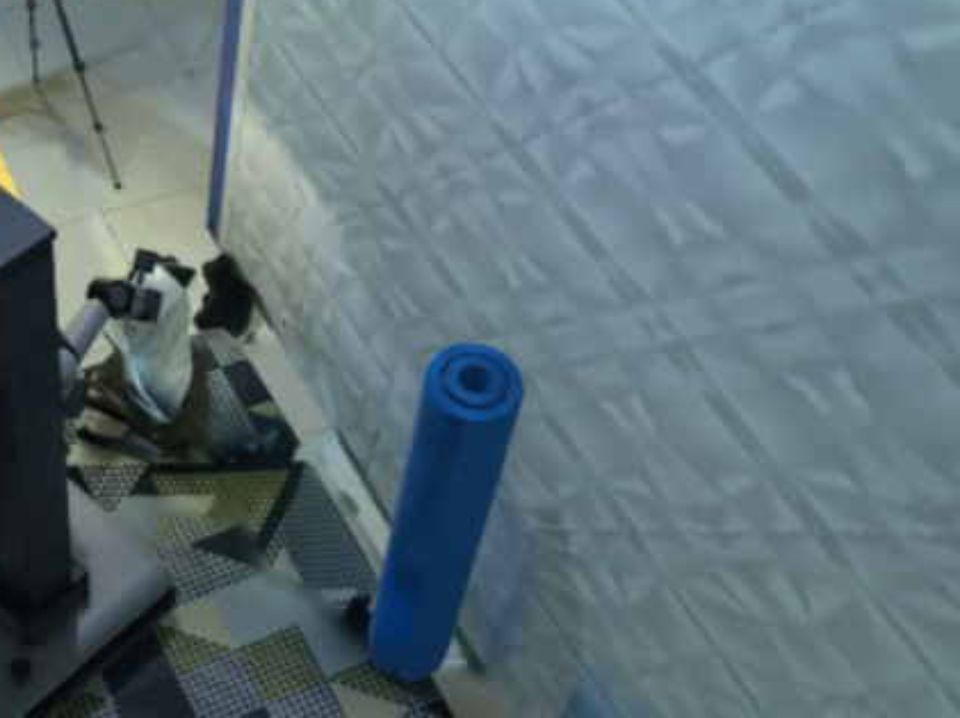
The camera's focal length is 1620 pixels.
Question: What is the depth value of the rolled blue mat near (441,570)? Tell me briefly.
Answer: About 2.9 meters.

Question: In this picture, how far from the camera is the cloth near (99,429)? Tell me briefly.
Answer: Looks like 3.5 meters.

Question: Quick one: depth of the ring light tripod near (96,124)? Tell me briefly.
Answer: Approximately 3.9 meters.

